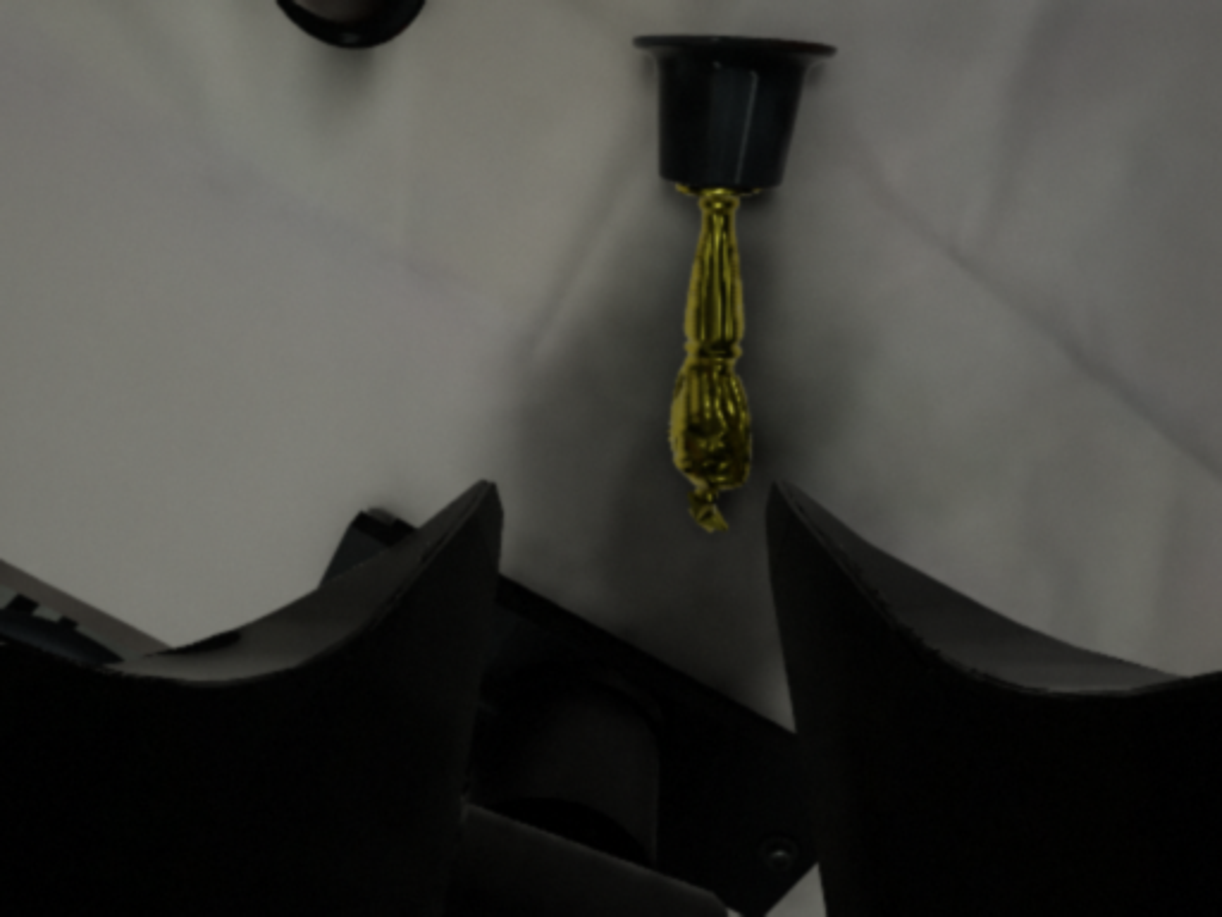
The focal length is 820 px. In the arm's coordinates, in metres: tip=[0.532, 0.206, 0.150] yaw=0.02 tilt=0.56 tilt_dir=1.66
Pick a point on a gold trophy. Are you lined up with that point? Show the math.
Gold trophy: at (707, 89)
Where the gripper would land: (654, 319)
Offset right in the image ≈ 0.013 m
Offset up in the image ≈ 0.064 m
Image right, in the arm's axes = (cos(yaw), sin(yaw)) = (cos(0.02), sin(0.02)) = (1.000, 0.020)
Image up, in the arm's axes = (-sin(yaw), cos(yaw)) = (-0.020, 1.000)
Move = offset right × image right + offset up × image up = 0.013 × (1.000, 0.020) + 0.064 × (-0.020, 1.000) = (0.012, 0.064) m
Target = tip + move = (0.532, 0.206) + (0.012, 0.064) = (0.544, 0.270) m
Length of the move = √(0.012² + 0.064²) = 0.065 m
Lined up (within 0.02 m)? 0.065 ≥ 0.02, so no
